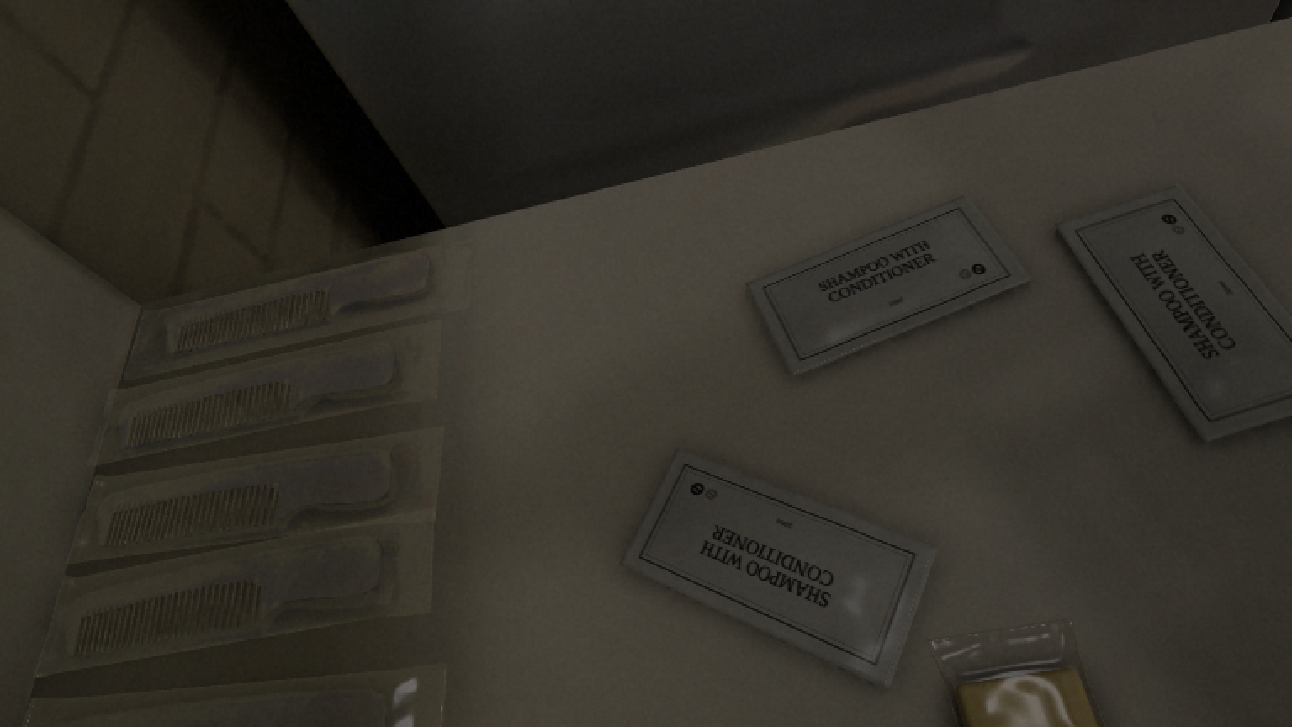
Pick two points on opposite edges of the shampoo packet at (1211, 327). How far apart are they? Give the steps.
Physical size ≈ 9.3 cm
Edge pixels: (1124, 200), (1275, 420)
Apparent size = √((1275 − 1124)² + (420 − 200)²) = 267 px
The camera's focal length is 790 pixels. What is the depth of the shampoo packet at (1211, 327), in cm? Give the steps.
Depth = focal length × physical size / apparent size = 790 × 9.3 / 267 = 27.5 cm
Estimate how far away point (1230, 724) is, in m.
0.21
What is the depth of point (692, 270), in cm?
33.1
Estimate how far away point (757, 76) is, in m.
0.56
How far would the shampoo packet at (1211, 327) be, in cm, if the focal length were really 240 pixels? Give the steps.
Depth = focal length × physical size / apparent size = 240 × 9.3 / 267 = 8.4 cm
